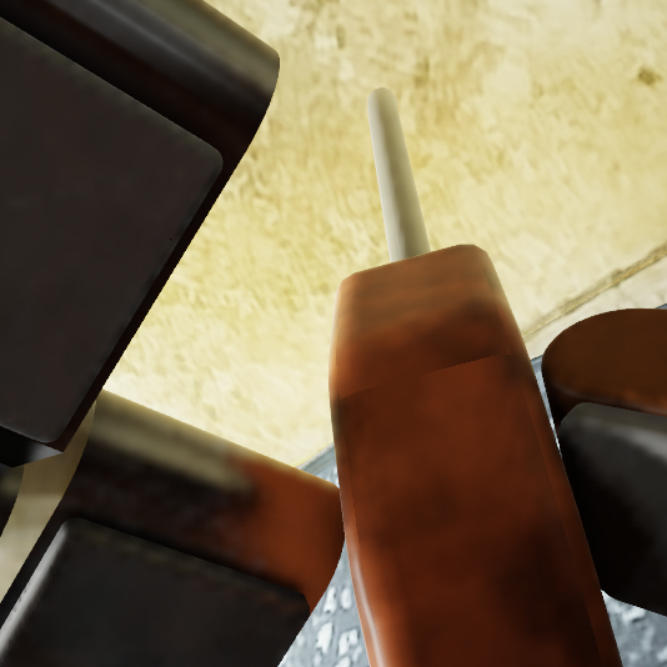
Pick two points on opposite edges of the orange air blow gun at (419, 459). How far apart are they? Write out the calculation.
Physical span ~ 2.0 cm
Endpoints: (338, 483), (550, 422)
Span in the image = sqrt((550 - 338)**2 + (483 - 422)**2) = 221 px
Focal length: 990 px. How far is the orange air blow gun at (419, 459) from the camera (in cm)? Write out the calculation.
Distance from the camera = focal length * physical span / span in the image = 990 * 2.0 / 221 = 9.0 cm
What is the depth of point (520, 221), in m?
0.60
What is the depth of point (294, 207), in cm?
60.2
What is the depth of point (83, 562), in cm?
8.7
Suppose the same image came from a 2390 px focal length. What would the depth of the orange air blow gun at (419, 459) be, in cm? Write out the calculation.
Distance from the camera = focal length * physical span / span in the image = 2390 * 2.0 / 221 = 21.6 cm
